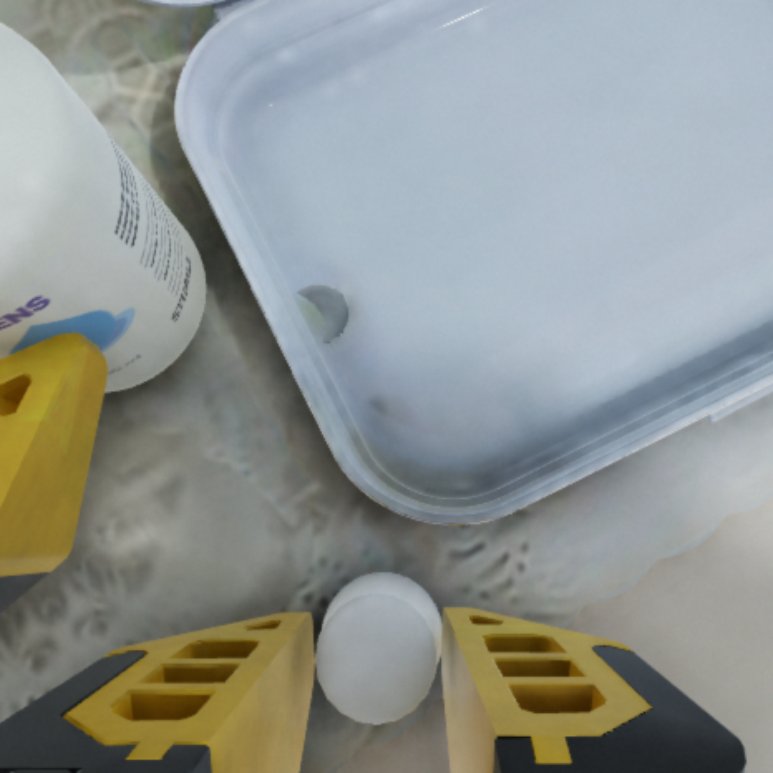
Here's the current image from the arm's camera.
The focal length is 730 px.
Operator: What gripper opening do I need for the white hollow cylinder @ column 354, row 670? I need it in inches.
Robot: About 0.8 inches
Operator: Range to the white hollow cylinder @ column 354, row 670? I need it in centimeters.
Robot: About 11.9 centimeters
